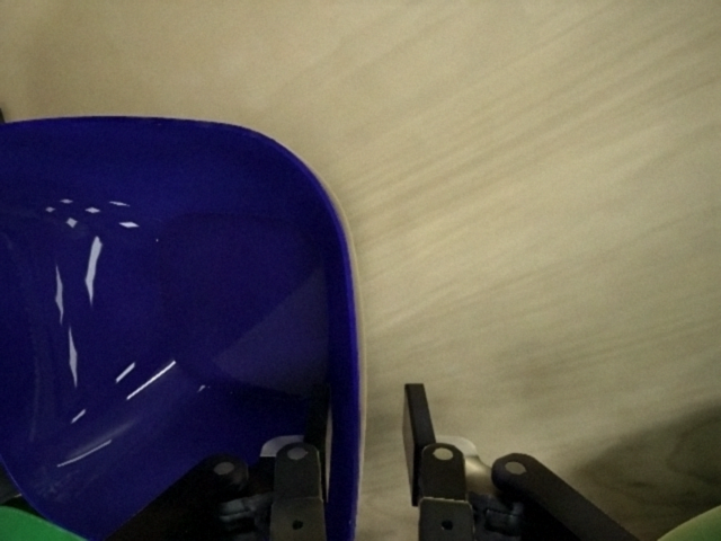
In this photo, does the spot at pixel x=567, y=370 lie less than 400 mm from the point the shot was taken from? yes
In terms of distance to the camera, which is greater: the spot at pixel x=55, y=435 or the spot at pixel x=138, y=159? the spot at pixel x=55, y=435
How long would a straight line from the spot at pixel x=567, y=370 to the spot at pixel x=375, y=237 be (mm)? about 107 mm
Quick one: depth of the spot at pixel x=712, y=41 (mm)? about 183 mm
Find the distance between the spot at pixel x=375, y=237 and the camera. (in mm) about 246 mm
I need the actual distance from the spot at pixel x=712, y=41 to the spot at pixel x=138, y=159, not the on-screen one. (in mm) about 234 mm
